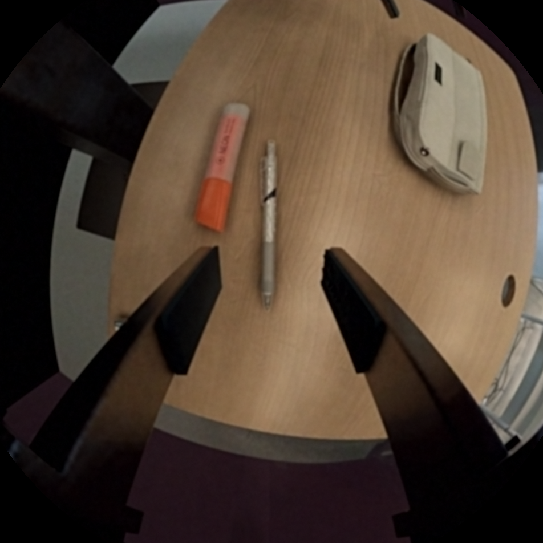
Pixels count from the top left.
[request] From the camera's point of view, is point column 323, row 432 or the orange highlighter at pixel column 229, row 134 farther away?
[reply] point column 323, row 432
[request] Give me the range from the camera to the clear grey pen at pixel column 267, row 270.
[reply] 18 centimetres
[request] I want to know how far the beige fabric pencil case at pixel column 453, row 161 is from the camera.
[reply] 14 centimetres
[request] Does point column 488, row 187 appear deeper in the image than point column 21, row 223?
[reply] no
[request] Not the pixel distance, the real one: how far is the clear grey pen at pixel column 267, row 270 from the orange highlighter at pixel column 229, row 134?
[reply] 12 centimetres
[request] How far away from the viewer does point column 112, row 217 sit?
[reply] 56 centimetres
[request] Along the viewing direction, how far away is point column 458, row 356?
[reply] 21 centimetres
